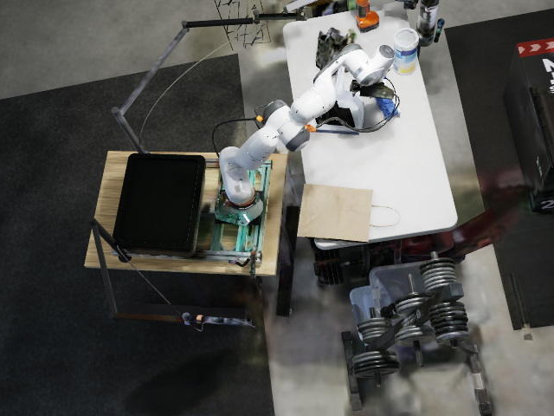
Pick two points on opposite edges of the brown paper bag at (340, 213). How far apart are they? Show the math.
Actual size ≈ 30.1 cm
Opposite edges: (300, 210), (370, 216)
Size in pixels = √((370 - 300)² + (216 - 210)²) = 70 px
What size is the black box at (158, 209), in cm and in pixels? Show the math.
Actual size ≈ 47.1 cm
Opposite edges: (152, 254), (166, 154)
Size in pixels = √((166 - 152)² + (254 - 154)²) = 101 px
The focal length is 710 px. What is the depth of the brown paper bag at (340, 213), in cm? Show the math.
Distance = focal length · actual size / size in pixels = 710 · 30.1 / 70 = 305.3 cm
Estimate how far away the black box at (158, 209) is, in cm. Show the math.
Distance = focal length · actual size / size in pixels = 710 · 47.1 / 101 = 331.1 cm
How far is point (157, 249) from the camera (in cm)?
310.7
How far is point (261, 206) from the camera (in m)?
3.25
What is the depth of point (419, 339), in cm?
288.6
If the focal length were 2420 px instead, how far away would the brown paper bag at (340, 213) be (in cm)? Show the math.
Distance = focal length · actual size / size in pixels = 2420 · 30.1 / 70 = 1040.6 cm
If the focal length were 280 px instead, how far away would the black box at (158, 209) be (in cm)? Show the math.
Distance = focal length · actual size / size in pixels = 280 · 47.1 / 101 = 130.6 cm
